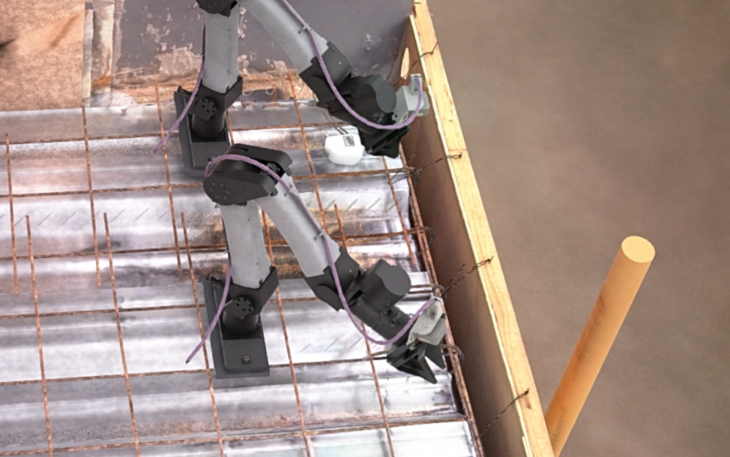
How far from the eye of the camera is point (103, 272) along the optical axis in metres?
3.505

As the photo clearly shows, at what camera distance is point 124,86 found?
3765 mm

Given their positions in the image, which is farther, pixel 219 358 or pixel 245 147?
pixel 219 358

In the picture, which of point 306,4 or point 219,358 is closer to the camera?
point 219,358

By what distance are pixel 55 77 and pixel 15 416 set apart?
2.540 ft

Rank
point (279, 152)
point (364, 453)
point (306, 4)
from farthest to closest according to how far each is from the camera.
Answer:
point (306, 4), point (364, 453), point (279, 152)

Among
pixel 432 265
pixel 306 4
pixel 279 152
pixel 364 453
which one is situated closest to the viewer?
pixel 279 152

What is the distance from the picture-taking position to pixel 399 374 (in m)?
3.437

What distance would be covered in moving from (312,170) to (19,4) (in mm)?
655

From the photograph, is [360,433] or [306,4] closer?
[360,433]

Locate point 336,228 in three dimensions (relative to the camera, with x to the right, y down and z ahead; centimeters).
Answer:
(-5.7, 0.0, 364.8)

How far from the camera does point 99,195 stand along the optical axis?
11.680 ft

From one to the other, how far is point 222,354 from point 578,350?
76.9cm

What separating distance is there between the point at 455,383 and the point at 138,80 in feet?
3.012

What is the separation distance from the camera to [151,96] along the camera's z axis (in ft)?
12.600

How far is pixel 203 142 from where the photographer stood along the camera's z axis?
11.882 ft

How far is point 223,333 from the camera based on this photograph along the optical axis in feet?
10.838

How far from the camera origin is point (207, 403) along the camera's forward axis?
10.951ft

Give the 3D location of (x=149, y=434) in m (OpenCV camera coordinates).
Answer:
(-0.384, 0.367, 3.273)

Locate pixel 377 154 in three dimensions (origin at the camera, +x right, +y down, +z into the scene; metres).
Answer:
(0.024, -0.140, 3.501)

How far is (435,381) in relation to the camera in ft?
10.454

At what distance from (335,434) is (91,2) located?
100.7 centimetres

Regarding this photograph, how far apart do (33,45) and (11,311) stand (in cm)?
58.2
